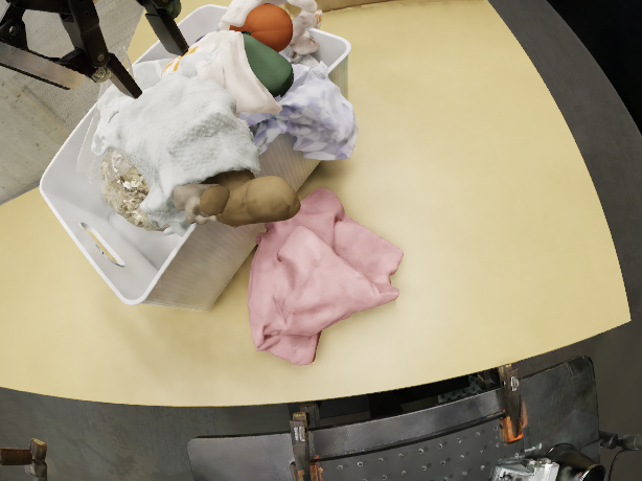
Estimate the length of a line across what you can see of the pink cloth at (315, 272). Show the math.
Real span ≈ 18.5 cm
Edge pixels: (249, 322), (371, 231)
Span in the image = √((371 − 249)² + (322 − 231)²) = 152 px
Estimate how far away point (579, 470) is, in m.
0.260
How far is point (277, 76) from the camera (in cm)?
29.4
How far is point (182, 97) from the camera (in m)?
0.276
